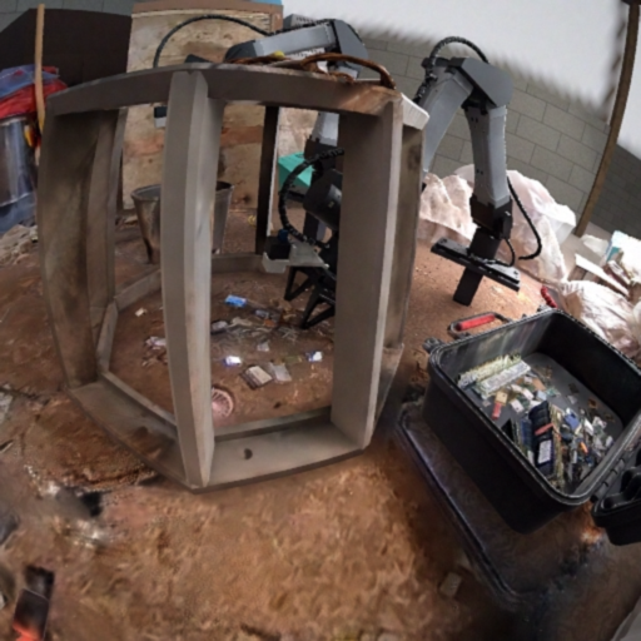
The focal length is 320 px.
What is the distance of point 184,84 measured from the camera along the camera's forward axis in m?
0.13

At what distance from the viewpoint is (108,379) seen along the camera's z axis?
333 millimetres

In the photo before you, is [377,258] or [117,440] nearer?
[377,258]

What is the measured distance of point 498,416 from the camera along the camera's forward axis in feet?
1.31

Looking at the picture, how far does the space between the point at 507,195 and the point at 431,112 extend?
0.25 meters

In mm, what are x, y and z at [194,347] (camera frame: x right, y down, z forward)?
(-87, 19, 211)

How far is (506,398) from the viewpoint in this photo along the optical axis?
1.409 ft

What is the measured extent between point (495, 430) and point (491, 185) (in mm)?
435

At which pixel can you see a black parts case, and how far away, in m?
(505, 466), 0.271 m

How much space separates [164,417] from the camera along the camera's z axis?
12.24 inches

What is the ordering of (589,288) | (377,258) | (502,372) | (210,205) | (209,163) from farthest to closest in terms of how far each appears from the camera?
(589,288), (502,372), (377,258), (210,205), (209,163)

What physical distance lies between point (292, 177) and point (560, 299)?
953 millimetres

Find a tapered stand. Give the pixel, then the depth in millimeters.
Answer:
(87, 203), 241 millimeters

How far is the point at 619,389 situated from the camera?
0.38 meters

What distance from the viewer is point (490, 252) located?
0.60 m

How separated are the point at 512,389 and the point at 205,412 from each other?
0.44 metres

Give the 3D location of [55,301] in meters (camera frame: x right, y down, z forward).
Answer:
(-0.281, -0.021, 0.262)

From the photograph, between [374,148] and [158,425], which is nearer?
[374,148]

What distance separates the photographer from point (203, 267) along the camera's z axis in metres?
0.21
